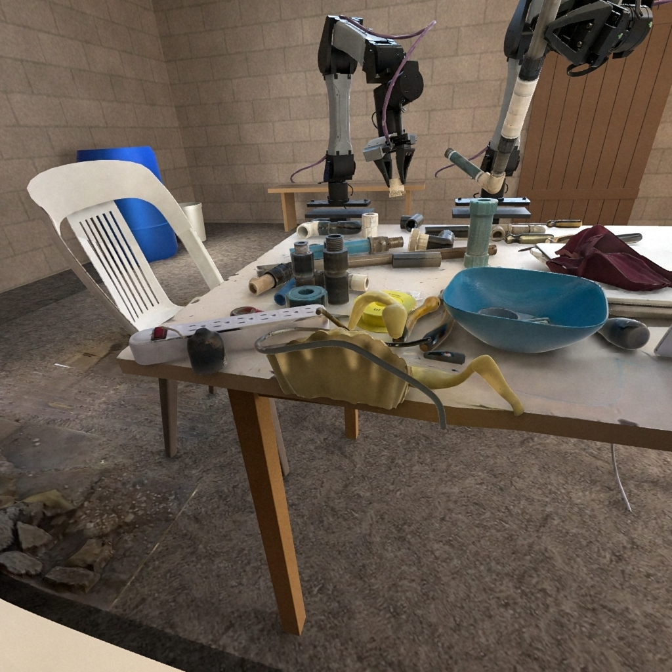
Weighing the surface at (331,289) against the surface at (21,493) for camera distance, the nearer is the surface at (331,289).
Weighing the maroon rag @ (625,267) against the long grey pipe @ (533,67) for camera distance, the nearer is the maroon rag.
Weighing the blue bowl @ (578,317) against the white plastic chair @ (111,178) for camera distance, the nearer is the blue bowl.
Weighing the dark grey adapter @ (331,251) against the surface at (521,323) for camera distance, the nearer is the surface at (521,323).
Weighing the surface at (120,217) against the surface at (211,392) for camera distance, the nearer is the surface at (120,217).
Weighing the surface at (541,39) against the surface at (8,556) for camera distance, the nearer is the surface at (541,39).
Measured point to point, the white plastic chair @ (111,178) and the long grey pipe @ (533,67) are 42.2 inches apart.
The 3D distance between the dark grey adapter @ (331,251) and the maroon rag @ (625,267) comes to 14.7 inches.
